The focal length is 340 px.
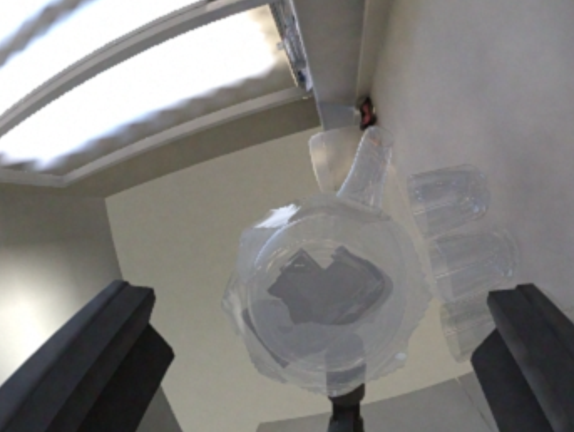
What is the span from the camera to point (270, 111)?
149.5cm

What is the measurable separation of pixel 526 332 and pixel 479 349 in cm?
2.2

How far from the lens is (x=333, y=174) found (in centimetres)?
117.9

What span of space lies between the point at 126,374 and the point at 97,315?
0.56 inches

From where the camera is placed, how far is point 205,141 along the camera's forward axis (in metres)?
1.68

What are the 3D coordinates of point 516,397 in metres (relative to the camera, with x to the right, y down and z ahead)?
(0.043, 0.037, 0.050)

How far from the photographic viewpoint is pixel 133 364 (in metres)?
0.07

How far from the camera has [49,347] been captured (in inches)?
2.05

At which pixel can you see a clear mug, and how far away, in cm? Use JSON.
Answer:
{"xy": [347, 280], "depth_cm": 9.3}

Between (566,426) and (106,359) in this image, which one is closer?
(566,426)

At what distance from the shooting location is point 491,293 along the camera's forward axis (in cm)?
6.2

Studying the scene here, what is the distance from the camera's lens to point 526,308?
0.181 ft

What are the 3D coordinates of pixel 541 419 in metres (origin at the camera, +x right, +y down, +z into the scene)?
(0.044, 0.038, 0.041)

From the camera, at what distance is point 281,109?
1.51 metres

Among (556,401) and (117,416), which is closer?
(556,401)
